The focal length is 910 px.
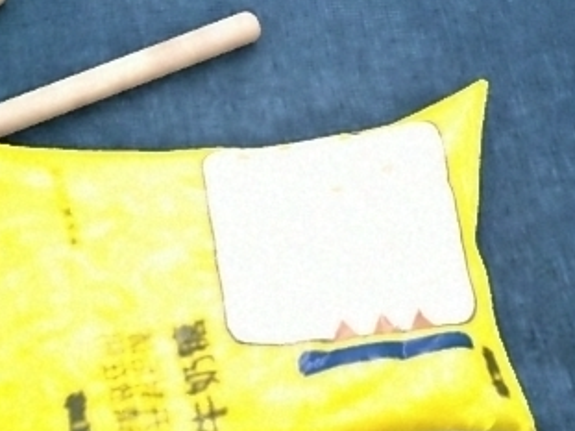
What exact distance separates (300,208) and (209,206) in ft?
0.131

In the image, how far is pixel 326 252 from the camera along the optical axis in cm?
40.0

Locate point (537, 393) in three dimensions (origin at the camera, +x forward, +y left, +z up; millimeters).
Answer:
(430, -121, -86)

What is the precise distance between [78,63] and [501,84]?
8.46 inches

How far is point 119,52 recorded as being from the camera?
469mm

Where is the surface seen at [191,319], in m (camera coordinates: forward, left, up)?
(0.383, 0.039, -0.043)

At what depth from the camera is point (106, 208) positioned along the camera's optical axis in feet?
1.338

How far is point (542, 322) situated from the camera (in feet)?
1.446

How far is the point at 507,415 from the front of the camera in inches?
14.99

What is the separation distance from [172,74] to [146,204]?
86 mm

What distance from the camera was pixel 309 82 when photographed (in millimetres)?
471

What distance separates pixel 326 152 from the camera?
16.70 inches

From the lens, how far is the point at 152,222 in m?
0.406
